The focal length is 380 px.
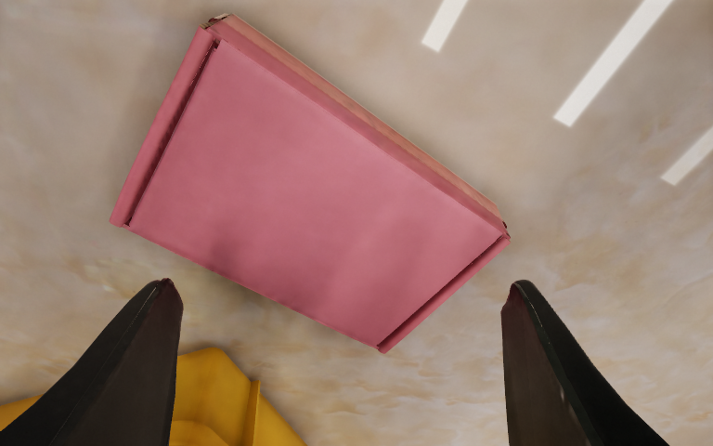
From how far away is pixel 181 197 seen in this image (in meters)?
0.135

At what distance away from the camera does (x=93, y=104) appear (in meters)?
0.142

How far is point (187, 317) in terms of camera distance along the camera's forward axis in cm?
20.4

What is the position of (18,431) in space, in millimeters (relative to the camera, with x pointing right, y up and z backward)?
(-58, -36, -66)

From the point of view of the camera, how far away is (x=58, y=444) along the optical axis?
0.064 m

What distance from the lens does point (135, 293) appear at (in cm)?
19.4

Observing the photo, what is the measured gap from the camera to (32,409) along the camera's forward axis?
0.069 m

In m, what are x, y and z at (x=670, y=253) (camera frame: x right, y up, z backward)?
(0.152, -0.015, -0.186)

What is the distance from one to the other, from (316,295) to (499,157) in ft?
0.311

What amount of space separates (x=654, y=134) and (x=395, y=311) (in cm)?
12.6

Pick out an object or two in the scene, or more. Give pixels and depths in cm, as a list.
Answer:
- pink box (296, 226): 14.3 cm

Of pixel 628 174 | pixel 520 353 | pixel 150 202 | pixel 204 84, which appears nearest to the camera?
pixel 520 353

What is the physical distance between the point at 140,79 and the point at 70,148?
44 millimetres

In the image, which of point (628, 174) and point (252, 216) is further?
point (628, 174)

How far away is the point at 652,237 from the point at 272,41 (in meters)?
0.188

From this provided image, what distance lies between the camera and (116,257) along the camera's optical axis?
181mm

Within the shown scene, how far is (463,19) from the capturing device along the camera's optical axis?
12.9 cm

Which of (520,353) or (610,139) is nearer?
(520,353)
